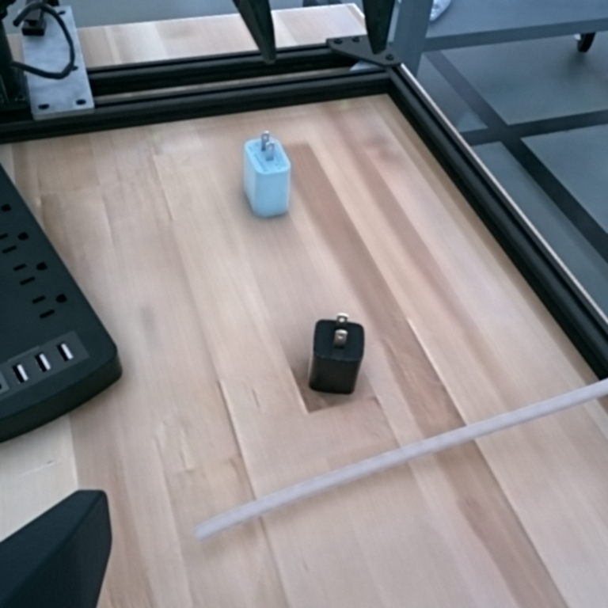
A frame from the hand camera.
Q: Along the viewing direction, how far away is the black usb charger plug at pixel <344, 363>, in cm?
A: roughly 37.7 cm
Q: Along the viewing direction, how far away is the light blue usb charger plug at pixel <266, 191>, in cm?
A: roughly 48.4 cm
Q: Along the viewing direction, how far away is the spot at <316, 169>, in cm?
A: roughly 54.9 cm
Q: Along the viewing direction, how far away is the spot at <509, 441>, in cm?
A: roughly 39.2 cm
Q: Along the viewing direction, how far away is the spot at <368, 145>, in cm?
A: roughly 57.6 cm
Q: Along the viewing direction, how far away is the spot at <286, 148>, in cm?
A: roughly 56.4 cm
